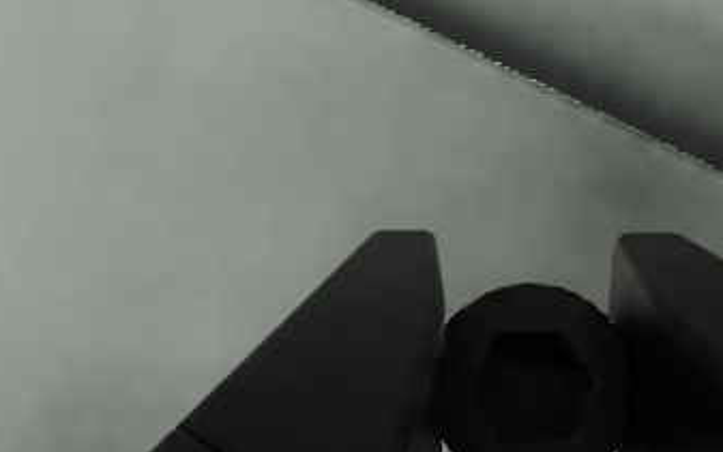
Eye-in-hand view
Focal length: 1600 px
Prompt: Would you say point x=713, y=99 lies more than 10 inches from where the camera is?
Response: no

Prompt: Looking at this photo, what's the depth of point x=273, y=63?
Response: around 6 inches

Prompt: Distance of point x=106, y=123 from the lens?
Response: around 6 inches

Prompt: For this image, determine the depth of point x=642, y=268.
Response: around 4 inches

Prompt: So how far away from us is point x=606, y=249 in this picture?
Response: around 6 inches

